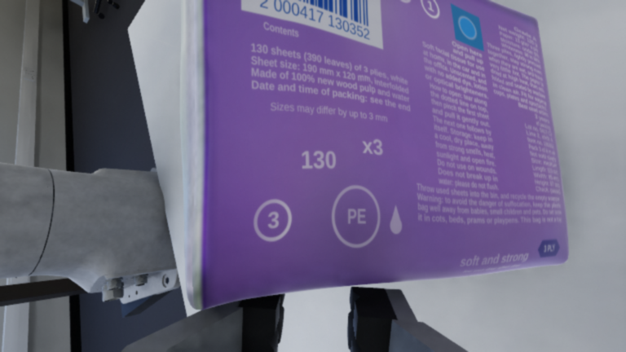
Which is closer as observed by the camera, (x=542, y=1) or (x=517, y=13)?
(x=517, y=13)

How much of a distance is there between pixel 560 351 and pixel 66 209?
38.6 centimetres

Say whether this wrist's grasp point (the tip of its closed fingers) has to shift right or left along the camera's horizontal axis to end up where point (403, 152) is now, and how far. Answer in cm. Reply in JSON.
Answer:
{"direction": "right", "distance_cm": 2.2}

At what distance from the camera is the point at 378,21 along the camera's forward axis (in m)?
0.074

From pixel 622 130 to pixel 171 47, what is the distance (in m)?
0.469

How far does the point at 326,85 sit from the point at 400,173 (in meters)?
0.028

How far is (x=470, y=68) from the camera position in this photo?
8.8 centimetres

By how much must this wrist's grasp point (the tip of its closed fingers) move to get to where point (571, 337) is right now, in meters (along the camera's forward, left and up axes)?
(0.044, -0.121, -0.037)

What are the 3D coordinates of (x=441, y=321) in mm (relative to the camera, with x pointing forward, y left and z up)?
(163, -75, -85)

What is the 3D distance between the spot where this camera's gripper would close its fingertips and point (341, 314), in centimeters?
12.5

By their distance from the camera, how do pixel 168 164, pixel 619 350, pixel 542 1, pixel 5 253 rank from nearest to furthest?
pixel 619 350
pixel 542 1
pixel 5 253
pixel 168 164

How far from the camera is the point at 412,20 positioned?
3.12 inches

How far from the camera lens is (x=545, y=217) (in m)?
0.091

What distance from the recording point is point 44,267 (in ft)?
0.890

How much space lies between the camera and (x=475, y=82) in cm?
8.8

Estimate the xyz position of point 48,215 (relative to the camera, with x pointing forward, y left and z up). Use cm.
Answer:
(25.9, 24.5, -3.7)

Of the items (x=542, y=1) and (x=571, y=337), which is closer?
(x=571, y=337)

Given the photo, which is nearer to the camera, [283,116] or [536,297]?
[283,116]

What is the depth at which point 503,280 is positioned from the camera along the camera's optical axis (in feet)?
0.492

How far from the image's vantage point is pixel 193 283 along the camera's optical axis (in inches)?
2.09

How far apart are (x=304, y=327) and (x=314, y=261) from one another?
18.0 centimetres

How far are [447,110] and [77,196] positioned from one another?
0.345 metres

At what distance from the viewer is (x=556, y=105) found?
0.488 ft

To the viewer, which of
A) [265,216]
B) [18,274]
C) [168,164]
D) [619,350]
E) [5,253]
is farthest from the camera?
[168,164]

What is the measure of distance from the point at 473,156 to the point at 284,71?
2.36 inches

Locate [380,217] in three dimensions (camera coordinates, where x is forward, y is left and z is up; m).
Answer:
(0.067, -0.016, -0.010)

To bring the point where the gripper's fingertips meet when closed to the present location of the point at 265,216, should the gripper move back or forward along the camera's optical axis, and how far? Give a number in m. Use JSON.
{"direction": "back", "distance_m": 0.030}
